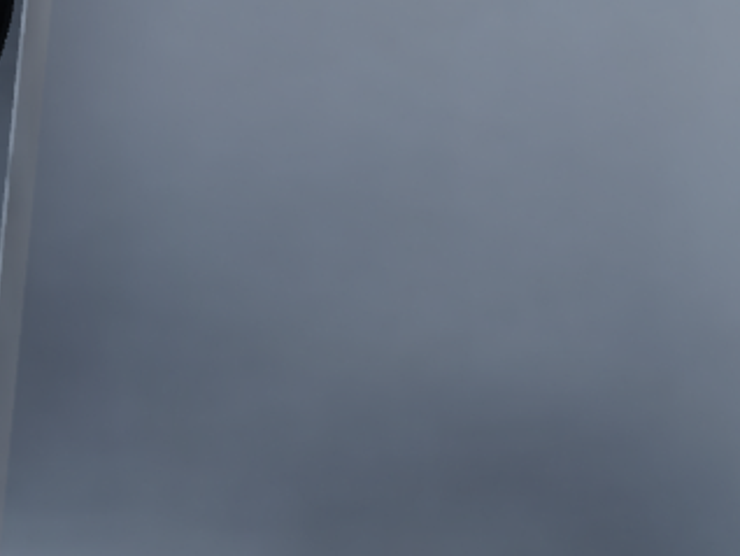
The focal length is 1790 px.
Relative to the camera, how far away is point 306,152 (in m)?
0.139

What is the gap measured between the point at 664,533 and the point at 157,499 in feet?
0.124

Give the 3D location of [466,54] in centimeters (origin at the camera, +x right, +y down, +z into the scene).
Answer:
(0.8, -1.8, 14.0)

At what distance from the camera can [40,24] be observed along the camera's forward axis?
143mm

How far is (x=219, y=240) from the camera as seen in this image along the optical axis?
138mm

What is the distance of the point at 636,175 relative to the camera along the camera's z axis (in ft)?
0.451

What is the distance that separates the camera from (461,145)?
139mm

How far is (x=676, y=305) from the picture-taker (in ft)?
0.443

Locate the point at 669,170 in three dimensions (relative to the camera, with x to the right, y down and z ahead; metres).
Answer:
(0.023, -0.008, 0.137)

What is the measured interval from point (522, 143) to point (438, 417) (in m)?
0.023

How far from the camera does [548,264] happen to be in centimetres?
13.6

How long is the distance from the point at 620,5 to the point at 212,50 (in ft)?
0.106

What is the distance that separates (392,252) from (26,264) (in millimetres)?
28

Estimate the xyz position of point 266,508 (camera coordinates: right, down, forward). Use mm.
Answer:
(-8, 17, 132)

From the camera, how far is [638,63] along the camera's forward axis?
0.458ft

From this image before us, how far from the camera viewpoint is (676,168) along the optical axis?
0.451ft
